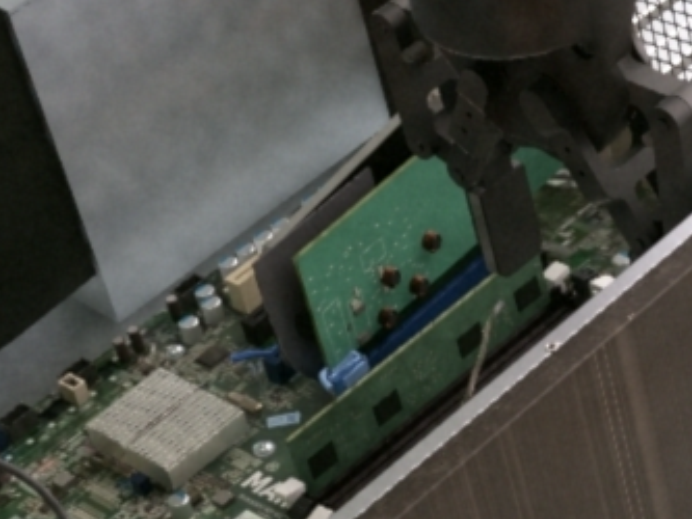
Camera-to-memory module at pixel (331, 445) range?
A. 97.4 centimeters
B. 46.0 centimeters
C. 436.3 centimeters
D. 206.1 centimeters
Answer:
A
what is distance of the surface at (622, 362) to the camera
A. 78.1 centimeters
B. 132.4 centimeters
Answer:
A
Which one's nearer, the surface at (21, 71) or the surface at (595, 358)?
A. the surface at (21, 71)
B. the surface at (595, 358)
Answer:
B
Say which is nearer to the lens: the surface at (25, 252) or the surface at (566, 106).
A. the surface at (566, 106)
B. the surface at (25, 252)
Answer:
A
Which is at a greater distance from the camera, the surface at (181, 11) or the surface at (410, 50)?
A. the surface at (410, 50)
B. the surface at (181, 11)
Answer:
B
